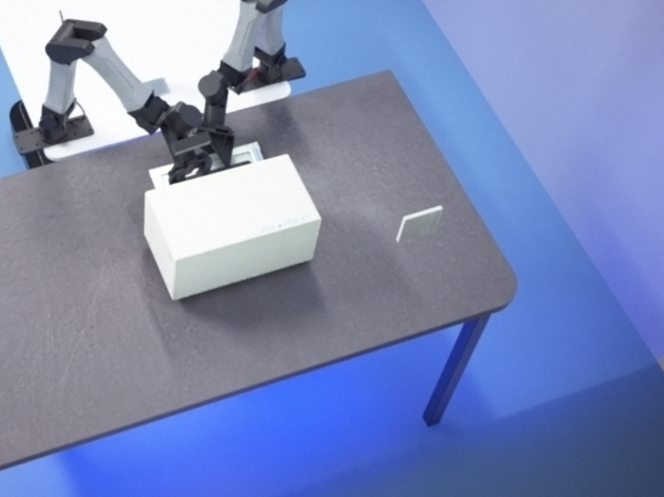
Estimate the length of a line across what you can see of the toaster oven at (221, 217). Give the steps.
True size ≈ 39.4 cm
Opposite edges: (147, 240), (307, 192)
Apparent size = √((307 − 147)² + (240 − 192)²) = 167 px
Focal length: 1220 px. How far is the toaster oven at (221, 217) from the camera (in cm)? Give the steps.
Distance = focal length × true size / apparent size = 1220 × 39.4 / 167 = 287.8 cm
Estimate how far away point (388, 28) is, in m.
4.538
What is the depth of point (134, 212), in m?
3.017
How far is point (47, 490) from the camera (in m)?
3.385
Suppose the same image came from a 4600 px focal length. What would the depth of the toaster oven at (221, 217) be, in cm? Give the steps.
Distance = focal length × true size / apparent size = 4600 × 39.4 / 167 = 1085.3 cm
